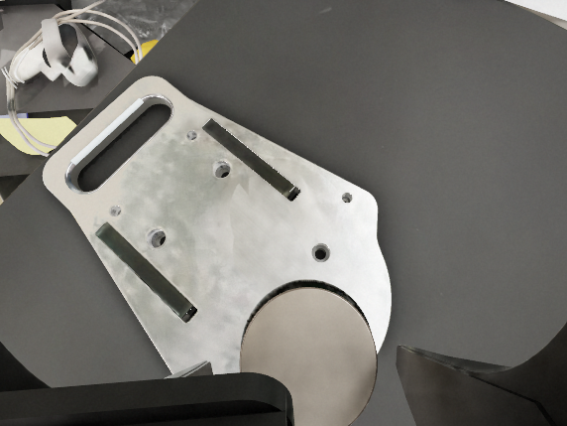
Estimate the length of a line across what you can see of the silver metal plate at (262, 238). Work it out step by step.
Physical size ≈ 17.2 cm
Edge pixels: (128, 305), (327, 170)
Size in pixels = √((327 - 128)² + (305 - 170)²) = 240 px
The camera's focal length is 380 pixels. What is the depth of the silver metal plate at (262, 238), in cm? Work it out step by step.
Depth = focal length · physical size / size in pixels = 380 · 17.2 / 240 = 27.2 cm
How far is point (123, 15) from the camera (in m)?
0.616
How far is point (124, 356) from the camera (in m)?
0.271
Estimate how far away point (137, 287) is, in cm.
26.7
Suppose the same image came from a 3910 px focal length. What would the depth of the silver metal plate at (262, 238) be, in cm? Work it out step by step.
Depth = focal length · physical size / size in pixels = 3910 · 17.2 / 240 = 280.2 cm
